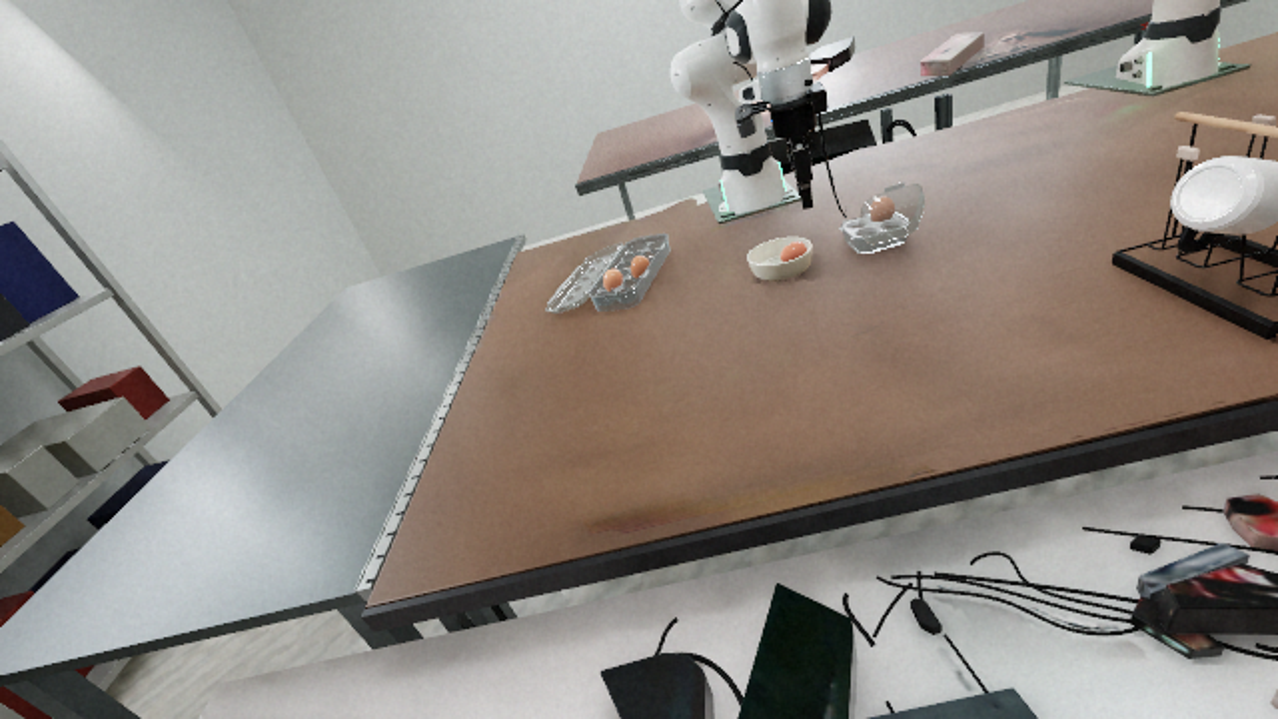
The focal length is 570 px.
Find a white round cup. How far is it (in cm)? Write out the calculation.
Position in the image: (1245, 184)
Edge pixels: (1211, 159), (1237, 235)
Apparent size = √((1237 − 1211)² + (235 − 159)²) = 80 px
Physical size ≈ 9.0 cm
Distance from the camera = focal length × physical size ÷ apparent size = 570 × 9.0 ÷ 80 = 64.1 cm
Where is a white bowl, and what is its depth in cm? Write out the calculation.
Position in the image: (771, 268)
Edge pixels: (748, 264), (810, 254)
Apparent size = √((810 − 748)² + (264 − 254)²) = 63 px
Physical size ≈ 11.0 cm
Distance from the camera = focal length × physical size ÷ apparent size = 570 × 11.0 ÷ 63 = 99.5 cm
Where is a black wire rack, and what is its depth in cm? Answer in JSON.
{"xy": [1159, 276], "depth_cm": 73.1}
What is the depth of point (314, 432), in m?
1.076
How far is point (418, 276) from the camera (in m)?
1.766
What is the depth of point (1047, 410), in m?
0.620
